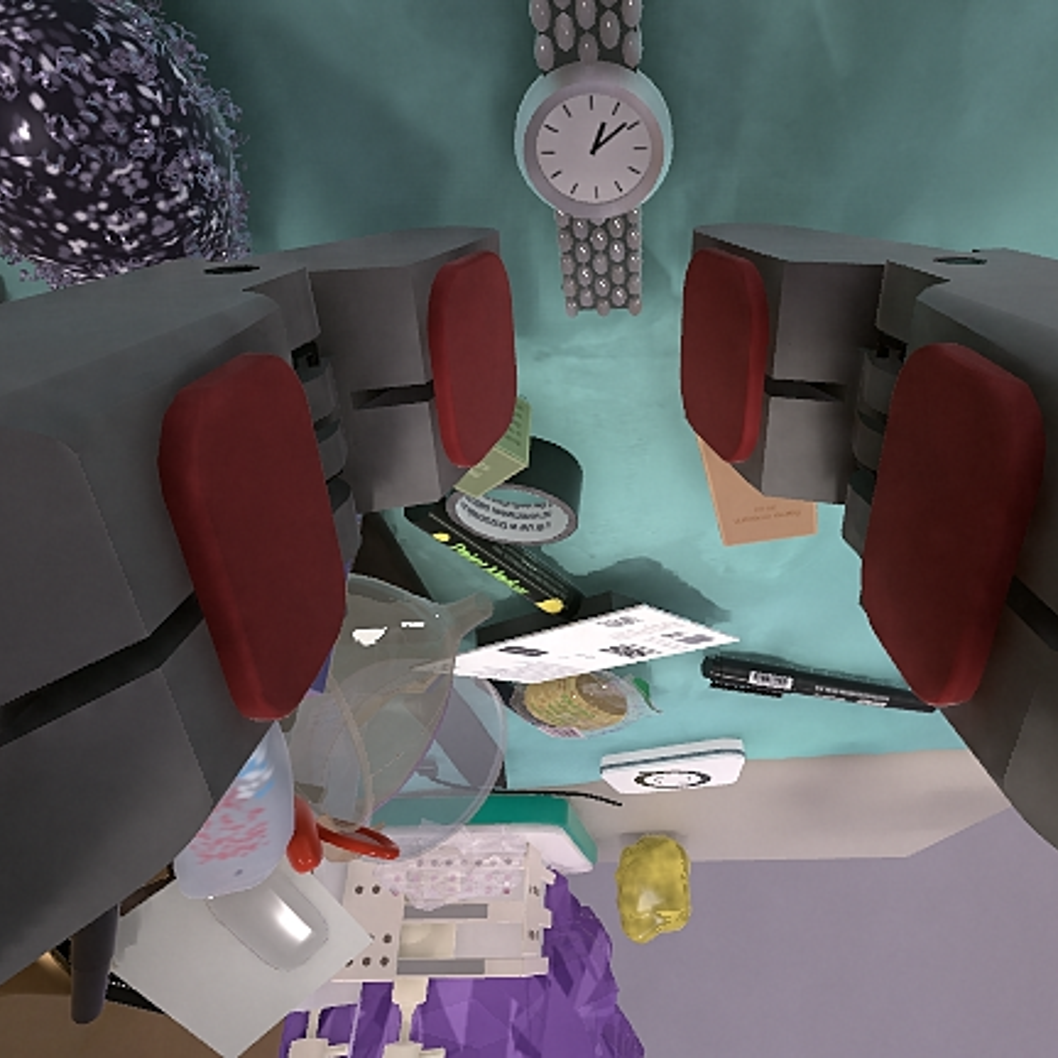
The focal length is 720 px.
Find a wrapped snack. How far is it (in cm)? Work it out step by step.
Location: (540, 706)
Edge pixels: (517, 715), (648, 695)
Size in the image = √((648 - 517)² + (715 - 695)²) = 133 px
Actual size ≈ 6.4 cm
Depth = focal length × actual size / size in the image = 720 × 6.4 / 133 = 34.6 cm
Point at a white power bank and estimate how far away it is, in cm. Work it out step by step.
Location: (706, 762)
Edge pixels: (602, 774), (743, 759)
Size in the image = √((743 - 602)² + (774 - 759)²) = 142 px
Actual size ≈ 9.8 cm
Depth = focal length × actual size / size in the image = 720 × 9.8 / 142 = 49.7 cm
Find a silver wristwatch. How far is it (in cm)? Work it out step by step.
Location: (586, 62)
Edge pixels: (516, 159), (671, 159)
Size in the image = 671 - 516 = 155 px
Actual size ≈ 2.6 cm
Depth = focal length × actual size / size in the image = 720 × 2.6 / 155 = 12.1 cm
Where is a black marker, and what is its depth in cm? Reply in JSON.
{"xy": [745, 669], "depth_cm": 33.6}
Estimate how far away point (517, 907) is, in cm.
60.6
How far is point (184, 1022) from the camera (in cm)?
23.8
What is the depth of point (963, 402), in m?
0.057
